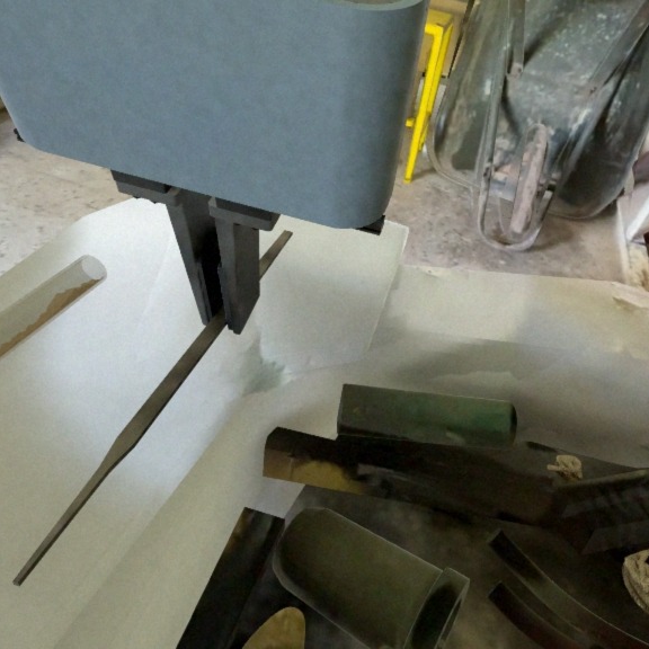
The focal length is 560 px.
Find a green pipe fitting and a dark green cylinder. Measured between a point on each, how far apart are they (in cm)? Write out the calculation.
Green pipe fitting: at (352, 556), depth ≈ 27.7 cm
Dark green cylinder: at (388, 406), depth ≈ 38.2 cm
Gap across the image ≈ 6.3 cm
Depth gap = 38.2 - 27.7 = 10.5 cm
Total distance = sqrt(gap across the image^2 + depth gap^2) = sqrt(6.3^2 + 10.5^2) = 12.2 cm
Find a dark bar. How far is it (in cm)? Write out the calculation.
Position in the image: (237, 571)
Opposite edges: (212, 574), (254, 595)
Span in pixels = sqrt((254 - 212)^2 + (595 - 574)^2) = 47 px
Physical span ≈ 2.5 cm
Depth = focal length * physical span / span in pixels = 560 * 2.5 / 47 = 29.8 cm
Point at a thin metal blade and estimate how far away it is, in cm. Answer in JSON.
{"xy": [117, 449], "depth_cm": 22.2}
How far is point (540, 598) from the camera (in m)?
0.32
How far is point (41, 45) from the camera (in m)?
0.18
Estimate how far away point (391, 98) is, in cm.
17.3
